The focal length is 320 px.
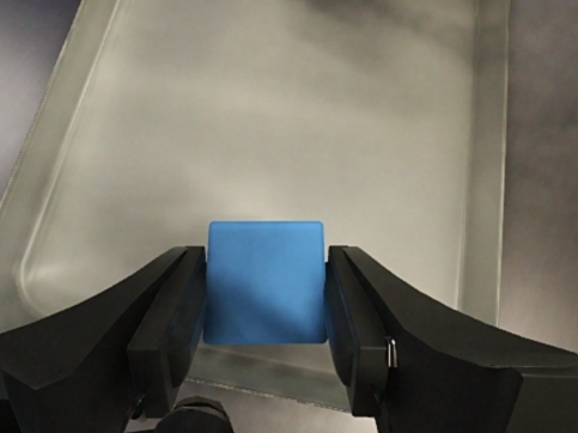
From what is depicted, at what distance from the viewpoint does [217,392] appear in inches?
6.54

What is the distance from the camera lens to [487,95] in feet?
0.637

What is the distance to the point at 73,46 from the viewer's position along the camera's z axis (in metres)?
0.177

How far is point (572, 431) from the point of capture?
0.156ft

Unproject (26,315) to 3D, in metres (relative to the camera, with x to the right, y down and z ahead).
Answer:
(-0.132, 0.049, 0.159)

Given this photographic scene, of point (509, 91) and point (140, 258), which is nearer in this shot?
point (140, 258)

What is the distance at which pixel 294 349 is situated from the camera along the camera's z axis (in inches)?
6.67

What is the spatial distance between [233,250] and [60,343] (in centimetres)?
5.0

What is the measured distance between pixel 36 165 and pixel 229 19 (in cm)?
14.3

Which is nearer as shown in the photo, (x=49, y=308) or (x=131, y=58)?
(x=49, y=308)

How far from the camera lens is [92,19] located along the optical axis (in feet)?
0.606

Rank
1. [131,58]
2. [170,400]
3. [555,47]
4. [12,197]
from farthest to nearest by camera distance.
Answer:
1. [555,47]
2. [131,58]
3. [12,197]
4. [170,400]

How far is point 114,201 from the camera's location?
176 mm

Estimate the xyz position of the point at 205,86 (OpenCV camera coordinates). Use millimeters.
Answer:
(-52, -80, 192)

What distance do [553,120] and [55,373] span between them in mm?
271

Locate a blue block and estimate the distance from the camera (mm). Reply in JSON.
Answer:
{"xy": [281, 270], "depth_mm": 101}

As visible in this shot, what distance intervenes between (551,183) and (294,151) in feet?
0.511

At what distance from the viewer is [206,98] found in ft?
0.626
